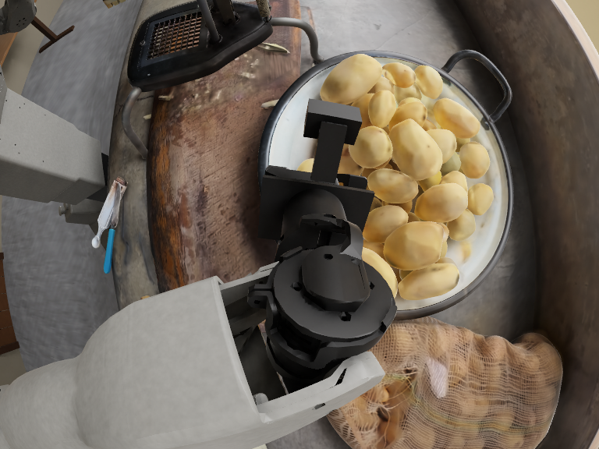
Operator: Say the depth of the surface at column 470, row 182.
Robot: About 17.1 in from the camera.
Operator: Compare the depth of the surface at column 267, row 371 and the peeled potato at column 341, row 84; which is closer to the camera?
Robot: The surface at column 267, row 371, I think.
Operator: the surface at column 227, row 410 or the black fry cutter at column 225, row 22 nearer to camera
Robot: The surface at column 227, row 410 is closer to the camera.
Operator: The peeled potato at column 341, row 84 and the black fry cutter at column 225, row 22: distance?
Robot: ~8.4 in
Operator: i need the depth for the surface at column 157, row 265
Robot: 17.5 in.
